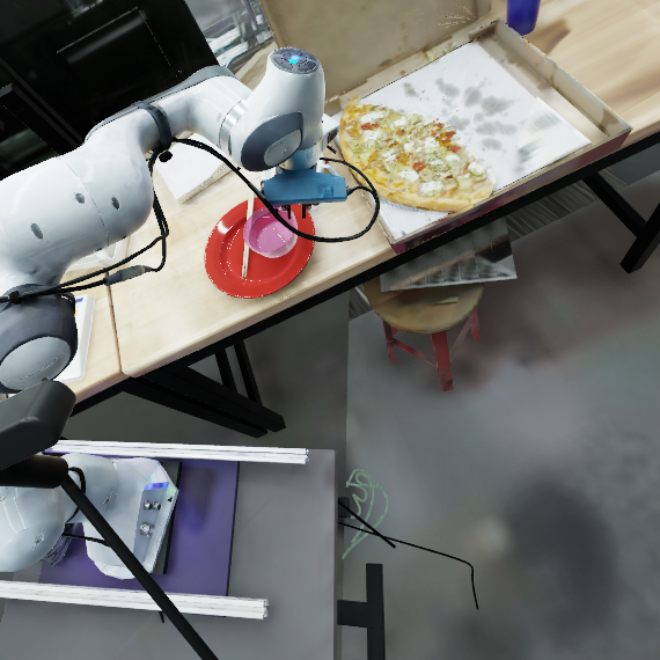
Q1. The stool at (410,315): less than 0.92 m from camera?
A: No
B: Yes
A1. A

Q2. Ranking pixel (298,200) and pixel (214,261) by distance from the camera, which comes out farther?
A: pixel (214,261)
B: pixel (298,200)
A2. A

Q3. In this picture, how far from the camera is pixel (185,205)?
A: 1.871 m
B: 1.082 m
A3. B

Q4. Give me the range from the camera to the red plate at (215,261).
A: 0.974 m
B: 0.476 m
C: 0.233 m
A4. A

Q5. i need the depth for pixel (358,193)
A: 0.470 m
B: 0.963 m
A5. B

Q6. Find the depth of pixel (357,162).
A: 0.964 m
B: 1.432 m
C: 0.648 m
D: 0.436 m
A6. A

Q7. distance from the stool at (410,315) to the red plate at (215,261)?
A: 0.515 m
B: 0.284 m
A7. A

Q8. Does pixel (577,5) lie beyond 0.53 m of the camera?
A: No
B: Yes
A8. B

